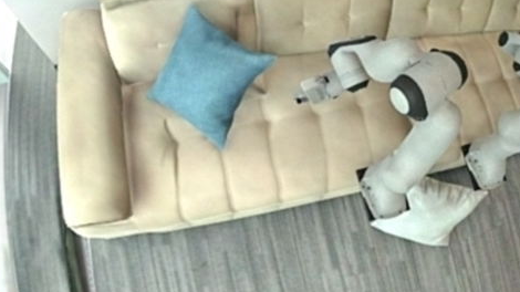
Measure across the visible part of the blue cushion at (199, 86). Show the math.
Physical size ~ 34.1 cm
Edges: (182, 117), (229, 37)
Size in the image = sqrt((229 - 182)**2 + (117 - 37)**2) = 93 px
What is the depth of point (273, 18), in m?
1.50
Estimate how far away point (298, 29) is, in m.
1.56
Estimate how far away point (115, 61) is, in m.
1.43
